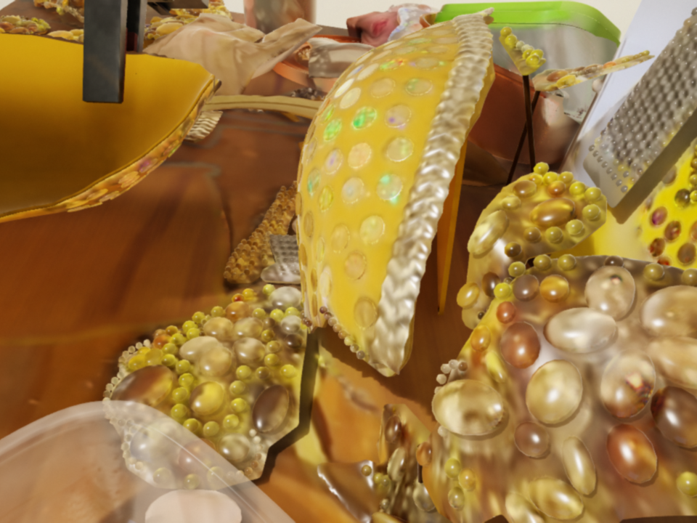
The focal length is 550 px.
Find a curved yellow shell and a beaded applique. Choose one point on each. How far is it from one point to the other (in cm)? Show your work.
Curved yellow shell: pixel (377, 179), depth ≈ 20.4 cm
Beaded applique: pixel (643, 359), depth ≈ 14.1 cm
Gap in the image plane ≈ 8.5 cm
Depth gap = 20.4 - 14.1 = 6.3 cm
Distance = √(gap in the image plane² + depth gap²) = √(8.5² + 6.3²) = 10.6 cm
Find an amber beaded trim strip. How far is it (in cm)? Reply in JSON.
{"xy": [250, 267], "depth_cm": 30.8}
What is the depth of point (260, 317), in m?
0.28
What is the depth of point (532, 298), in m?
0.16
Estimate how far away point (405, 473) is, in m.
0.21
